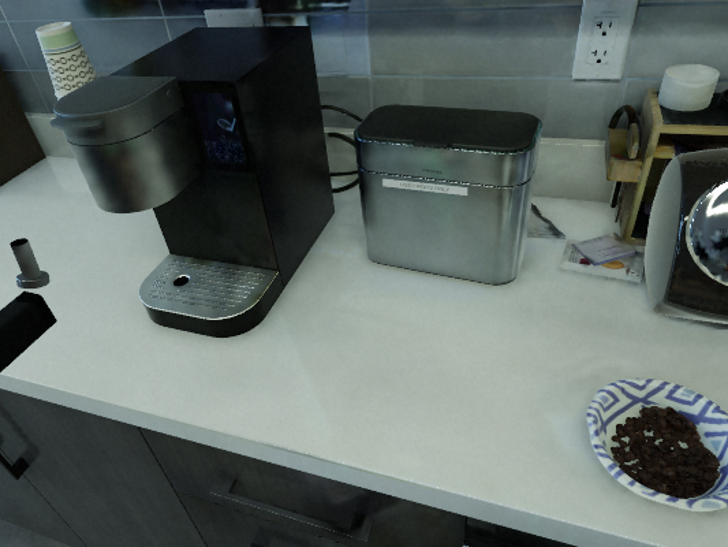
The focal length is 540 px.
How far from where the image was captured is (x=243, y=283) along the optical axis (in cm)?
78.5

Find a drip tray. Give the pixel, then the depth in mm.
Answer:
(189, 294), 775 mm

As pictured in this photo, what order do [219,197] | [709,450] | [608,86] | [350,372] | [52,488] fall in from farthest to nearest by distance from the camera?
[52,488] > [608,86] > [219,197] > [350,372] > [709,450]

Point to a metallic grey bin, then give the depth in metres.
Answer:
(455, 223), 0.755 metres

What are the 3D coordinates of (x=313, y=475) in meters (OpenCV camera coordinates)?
(-0.062, 0.245, 0.649)

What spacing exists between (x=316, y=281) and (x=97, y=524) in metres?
0.747

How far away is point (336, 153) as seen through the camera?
104.4 cm

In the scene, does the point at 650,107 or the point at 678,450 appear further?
the point at 650,107

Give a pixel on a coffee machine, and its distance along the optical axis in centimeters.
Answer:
[256,103], 67.1 centimeters

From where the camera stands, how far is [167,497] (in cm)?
85.9

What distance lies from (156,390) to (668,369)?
0.639 metres

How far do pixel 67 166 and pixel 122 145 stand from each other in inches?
30.93

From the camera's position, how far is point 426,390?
2.165 ft

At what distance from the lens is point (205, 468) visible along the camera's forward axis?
0.738 meters

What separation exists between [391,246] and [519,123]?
25.2 cm

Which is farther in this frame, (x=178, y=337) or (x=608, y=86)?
(x=608, y=86)

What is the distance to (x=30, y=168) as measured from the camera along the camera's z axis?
49.35 inches

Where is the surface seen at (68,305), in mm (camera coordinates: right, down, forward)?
(-475, 52, 841)

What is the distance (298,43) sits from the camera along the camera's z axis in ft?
2.479

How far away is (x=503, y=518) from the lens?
22.00 inches
